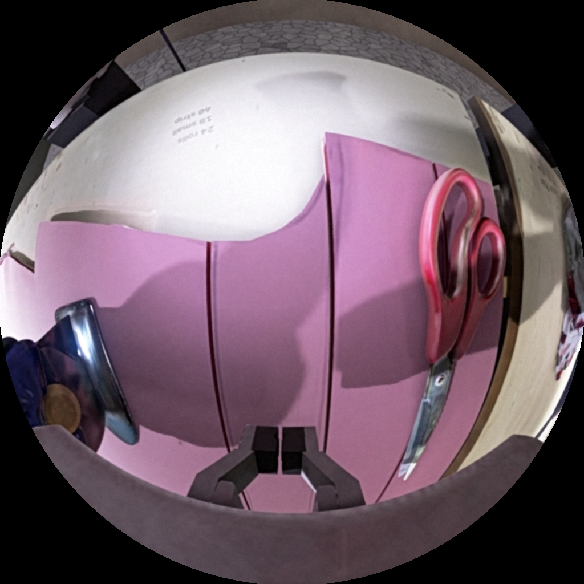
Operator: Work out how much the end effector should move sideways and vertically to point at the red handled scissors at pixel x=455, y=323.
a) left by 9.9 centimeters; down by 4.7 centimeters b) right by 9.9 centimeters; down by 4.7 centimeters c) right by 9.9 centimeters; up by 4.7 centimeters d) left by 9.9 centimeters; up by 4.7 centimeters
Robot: c
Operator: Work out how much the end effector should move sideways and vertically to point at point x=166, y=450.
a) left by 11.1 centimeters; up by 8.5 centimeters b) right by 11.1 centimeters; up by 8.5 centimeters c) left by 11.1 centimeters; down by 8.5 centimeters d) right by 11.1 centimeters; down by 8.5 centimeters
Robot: c
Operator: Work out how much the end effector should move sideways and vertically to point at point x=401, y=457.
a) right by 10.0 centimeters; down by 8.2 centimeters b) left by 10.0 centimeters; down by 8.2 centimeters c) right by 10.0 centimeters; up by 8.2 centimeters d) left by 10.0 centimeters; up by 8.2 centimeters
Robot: a
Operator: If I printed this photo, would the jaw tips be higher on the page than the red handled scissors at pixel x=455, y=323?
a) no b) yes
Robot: a
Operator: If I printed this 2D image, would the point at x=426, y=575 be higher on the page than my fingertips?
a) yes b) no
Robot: b
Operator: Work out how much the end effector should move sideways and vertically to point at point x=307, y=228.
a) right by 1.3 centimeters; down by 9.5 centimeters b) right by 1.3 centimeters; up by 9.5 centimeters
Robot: b
